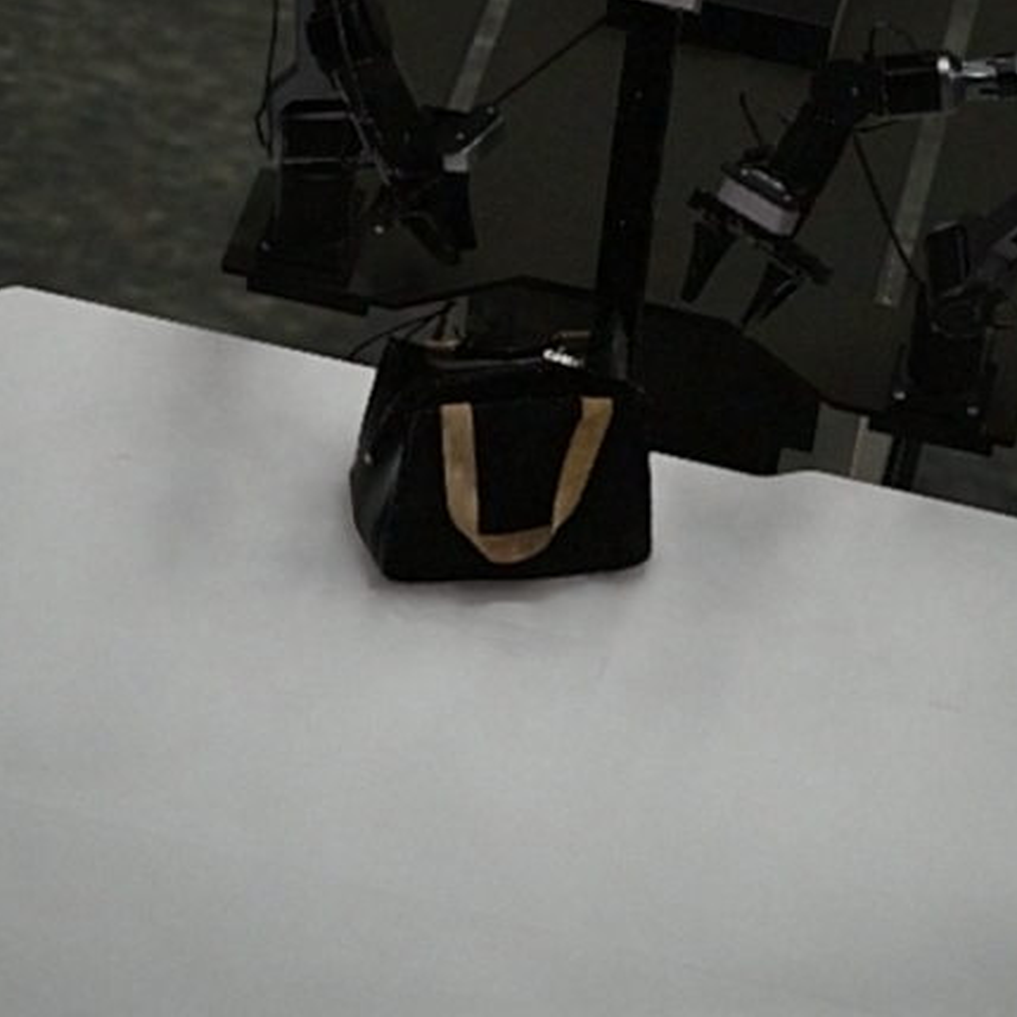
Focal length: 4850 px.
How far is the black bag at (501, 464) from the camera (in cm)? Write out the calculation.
True span ≈ 21.1 cm
Endpoints: (489, 348), (513, 580)
Span in pixels = √((513 - 489)² + (580 - 348)²) = 233 px
Distance = focal length × true span / span in pixels = 4850 × 21.1 / 233 = 439.2 cm
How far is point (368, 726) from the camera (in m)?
4.20
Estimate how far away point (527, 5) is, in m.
4.92
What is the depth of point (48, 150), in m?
5.82
